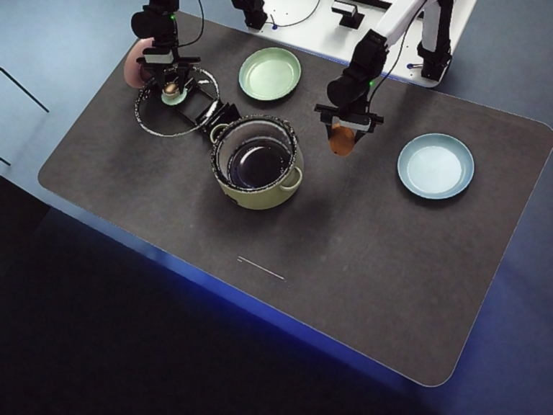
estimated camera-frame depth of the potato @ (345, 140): 1.24 m
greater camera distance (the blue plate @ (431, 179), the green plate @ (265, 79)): the green plate
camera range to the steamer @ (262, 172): 1.41 m
